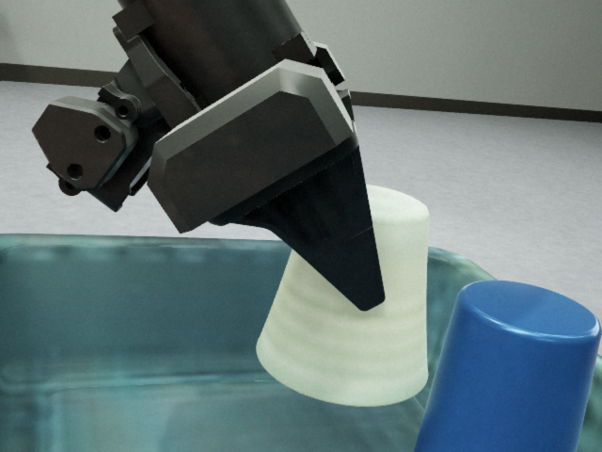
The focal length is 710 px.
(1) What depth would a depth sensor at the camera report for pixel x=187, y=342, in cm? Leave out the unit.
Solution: 39.4
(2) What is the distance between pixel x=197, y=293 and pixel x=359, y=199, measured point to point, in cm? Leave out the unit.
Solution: 16.2
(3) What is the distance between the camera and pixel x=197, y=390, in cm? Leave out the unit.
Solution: 36.6
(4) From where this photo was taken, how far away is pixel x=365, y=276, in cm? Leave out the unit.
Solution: 27.4
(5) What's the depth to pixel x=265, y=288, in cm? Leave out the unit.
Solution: 40.0
